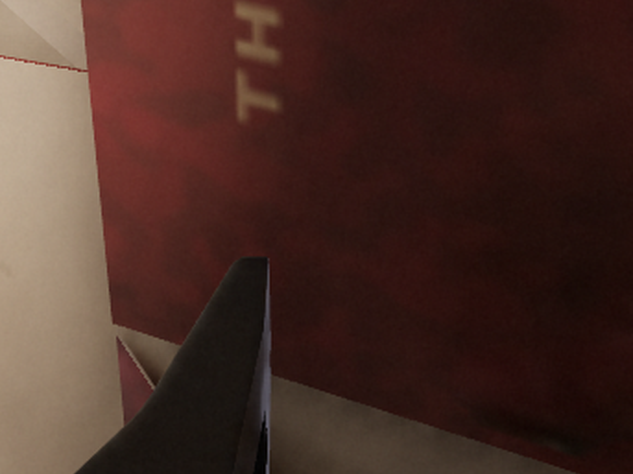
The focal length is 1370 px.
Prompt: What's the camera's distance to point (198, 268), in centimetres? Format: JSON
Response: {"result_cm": 15.8}

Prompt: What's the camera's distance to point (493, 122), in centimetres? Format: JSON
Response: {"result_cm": 12.9}

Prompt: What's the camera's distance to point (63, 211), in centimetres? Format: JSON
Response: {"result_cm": 17.0}

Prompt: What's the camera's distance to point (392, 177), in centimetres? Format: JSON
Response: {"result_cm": 13.8}

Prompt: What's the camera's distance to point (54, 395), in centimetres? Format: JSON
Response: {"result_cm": 19.2}

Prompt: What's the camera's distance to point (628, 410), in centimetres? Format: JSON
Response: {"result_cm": 14.4}

